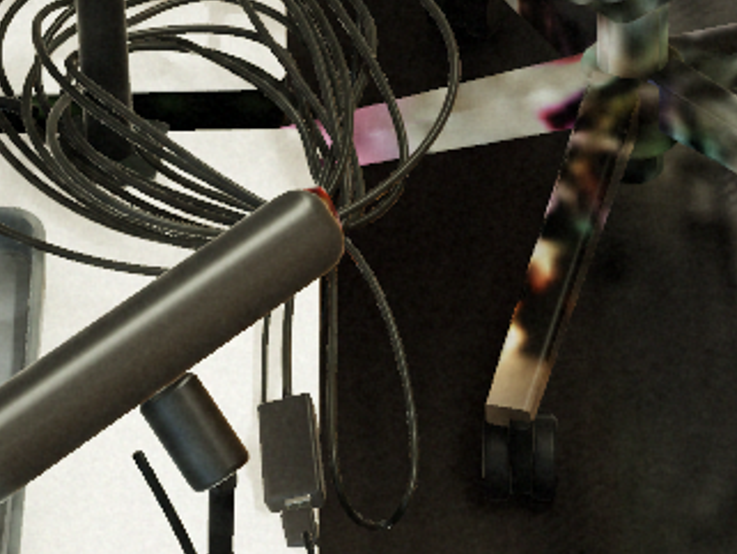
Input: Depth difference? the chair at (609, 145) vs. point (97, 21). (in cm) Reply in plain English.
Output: From the camera, the chair at (609, 145) is more distant than point (97, 21) by 108 cm.
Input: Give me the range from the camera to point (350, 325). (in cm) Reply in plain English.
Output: From the viewpoint of this photo, point (350, 325) is 353 cm away.
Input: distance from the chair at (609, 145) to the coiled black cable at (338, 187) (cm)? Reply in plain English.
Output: The real-world distance between the chair at (609, 145) and the coiled black cable at (338, 187) is approximately 108 cm.
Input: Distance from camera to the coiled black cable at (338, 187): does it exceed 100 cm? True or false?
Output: true
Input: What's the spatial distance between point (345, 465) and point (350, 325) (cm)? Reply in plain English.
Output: In the real scene, point (345, 465) and point (350, 325) are separated by 16 cm, point to point.
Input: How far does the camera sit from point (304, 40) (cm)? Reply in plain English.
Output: Point (304, 40) lies at roughly 249 cm from the camera.
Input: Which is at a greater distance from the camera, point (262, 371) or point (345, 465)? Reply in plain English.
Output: Of the pair point (262, 371) and point (345, 465), the one farther out is point (345, 465).
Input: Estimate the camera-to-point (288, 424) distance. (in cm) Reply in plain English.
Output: Relative to the camera, point (288, 424) sits at a depth of 223 cm.
